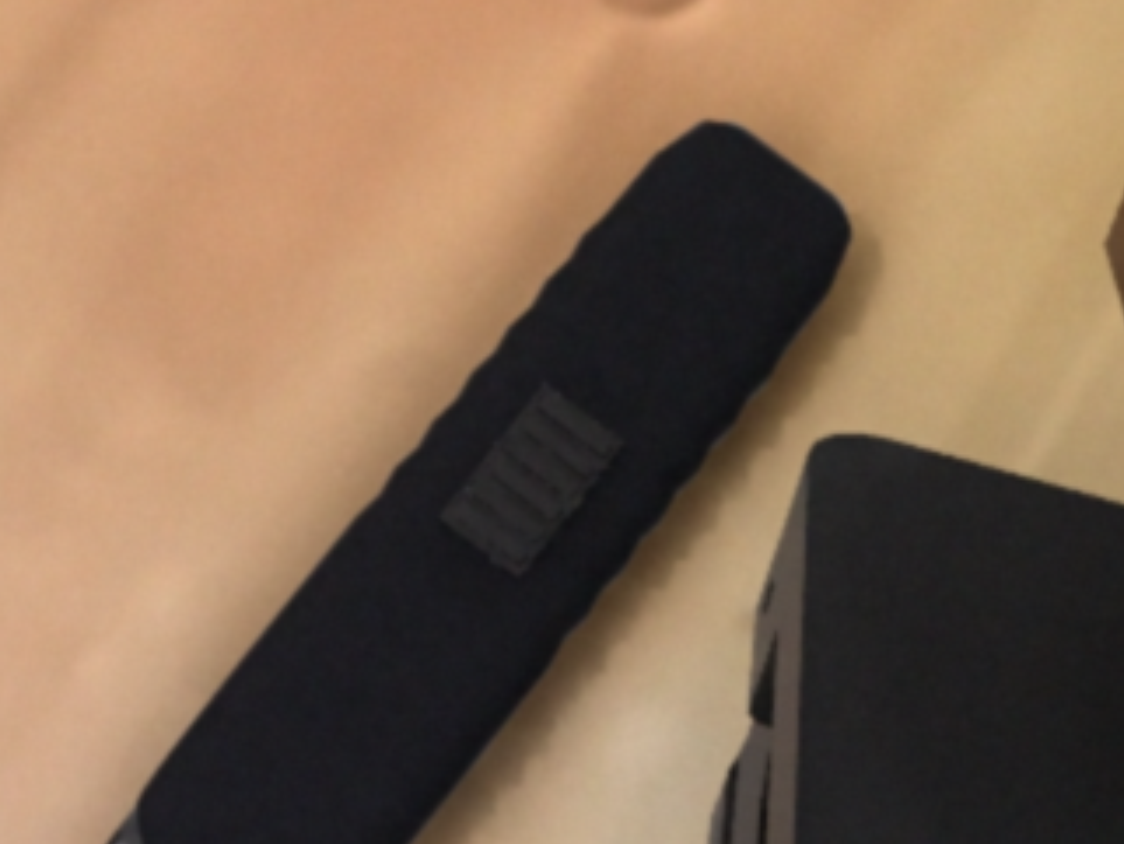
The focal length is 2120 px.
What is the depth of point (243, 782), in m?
0.194
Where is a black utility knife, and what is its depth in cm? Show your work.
Pixel: (337, 765)
Endpoints: (336, 541), (528, 695)
Span in pixels = √((528 - 336)² + (695 - 541)²) = 246 px
True span ≈ 2.3 cm
Distance from the camera = focal length · true span / span in pixels = 2120 · 2.3 / 246 = 19.8 cm
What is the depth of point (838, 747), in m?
0.112
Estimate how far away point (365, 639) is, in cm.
19.8
